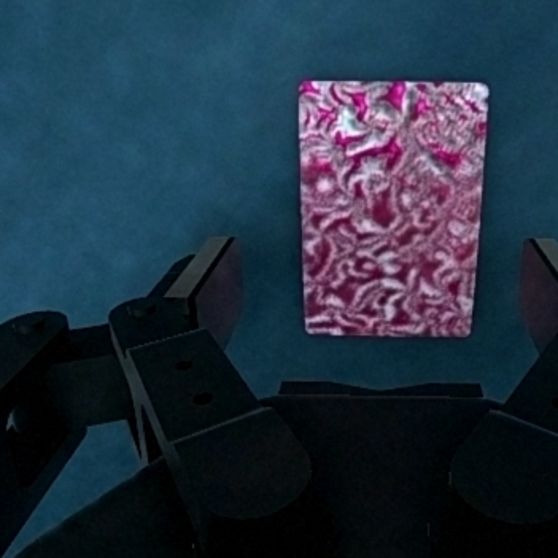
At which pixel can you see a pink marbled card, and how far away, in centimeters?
(360, 197), 17.4 centimeters

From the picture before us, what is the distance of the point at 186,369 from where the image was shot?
90 millimetres

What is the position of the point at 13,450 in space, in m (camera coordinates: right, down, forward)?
(-0.045, 0.029, 0.114)

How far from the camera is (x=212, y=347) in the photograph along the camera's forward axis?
0.092m

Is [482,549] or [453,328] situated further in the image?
[453,328]

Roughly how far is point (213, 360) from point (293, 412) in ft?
0.045

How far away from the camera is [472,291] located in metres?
0.183

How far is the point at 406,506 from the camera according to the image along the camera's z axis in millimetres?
69

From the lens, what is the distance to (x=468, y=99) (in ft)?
0.518

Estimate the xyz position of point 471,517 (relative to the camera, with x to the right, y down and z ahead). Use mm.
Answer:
(19, 23, 58)

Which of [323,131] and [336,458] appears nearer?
[336,458]

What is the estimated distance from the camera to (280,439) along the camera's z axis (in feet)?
0.224

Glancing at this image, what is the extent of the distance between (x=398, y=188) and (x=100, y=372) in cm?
10.0

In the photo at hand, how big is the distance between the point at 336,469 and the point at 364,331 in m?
0.123

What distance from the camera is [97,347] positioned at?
4.51 inches

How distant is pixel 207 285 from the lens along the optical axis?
129 mm

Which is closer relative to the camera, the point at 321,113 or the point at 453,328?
the point at 321,113

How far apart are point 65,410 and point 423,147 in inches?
4.48
